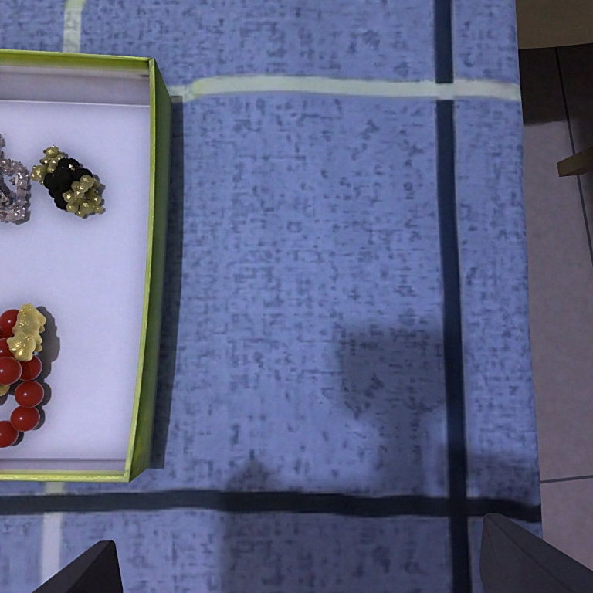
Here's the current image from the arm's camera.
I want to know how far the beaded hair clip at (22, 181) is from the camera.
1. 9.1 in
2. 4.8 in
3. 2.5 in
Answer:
1
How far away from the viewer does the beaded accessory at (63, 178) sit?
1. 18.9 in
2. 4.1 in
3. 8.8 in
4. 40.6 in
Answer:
3
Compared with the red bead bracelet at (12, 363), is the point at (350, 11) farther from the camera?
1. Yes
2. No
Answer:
1
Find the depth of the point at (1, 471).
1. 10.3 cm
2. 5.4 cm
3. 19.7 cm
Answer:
3
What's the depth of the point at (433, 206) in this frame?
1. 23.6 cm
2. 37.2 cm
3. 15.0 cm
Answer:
1
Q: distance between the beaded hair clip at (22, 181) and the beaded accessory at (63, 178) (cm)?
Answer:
2.2 cm
